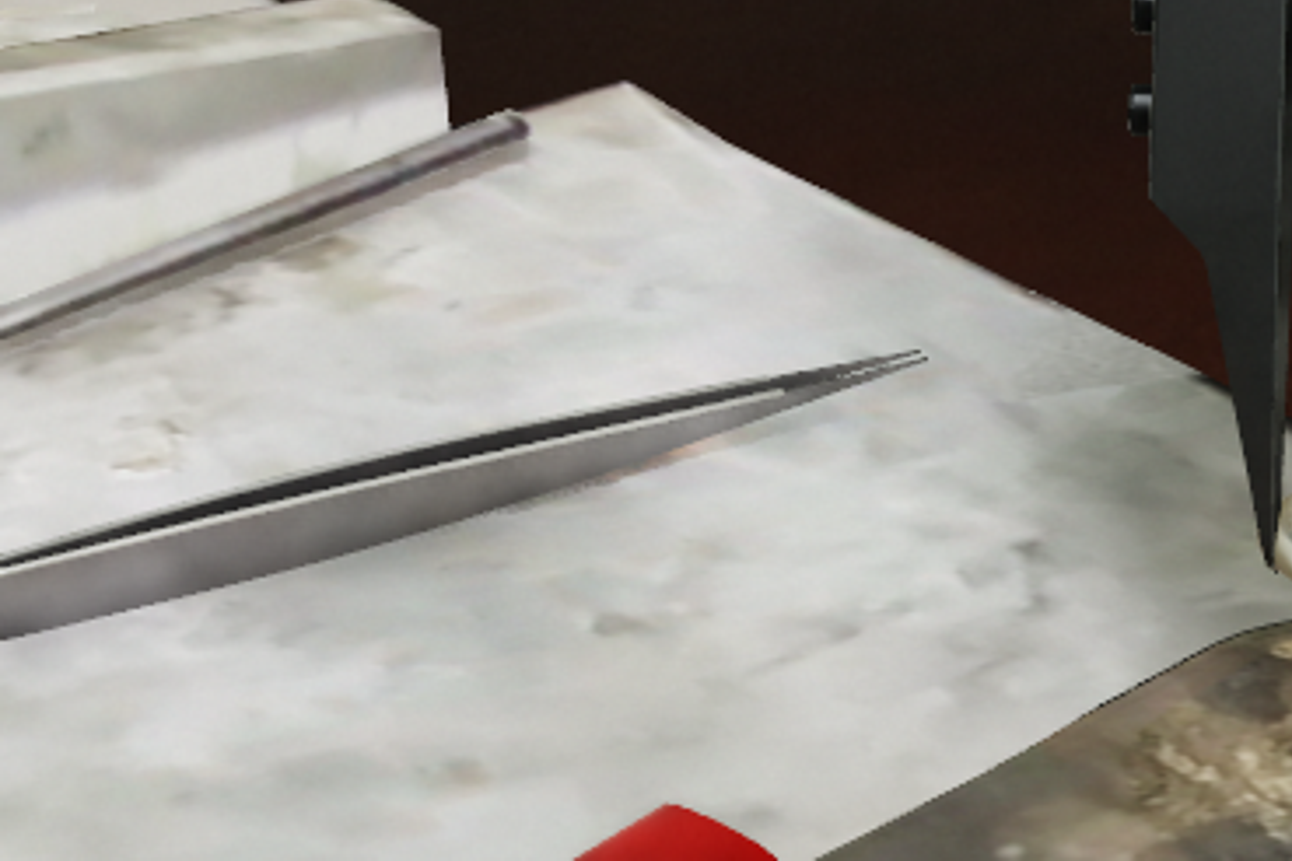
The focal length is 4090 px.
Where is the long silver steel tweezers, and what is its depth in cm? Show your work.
Location: (467, 467)
Opposite edges: (448, 436), (468, 517)
Span in pixels = √((468 - 448)² + (517 - 436)²) = 83 px
True span ≈ 1.1 cm
Distance = focal length × true span / span in pixels = 4090 × 1.1 / 83 = 54.2 cm
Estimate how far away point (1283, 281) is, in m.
0.390
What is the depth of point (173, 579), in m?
0.502
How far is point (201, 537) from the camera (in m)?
0.501
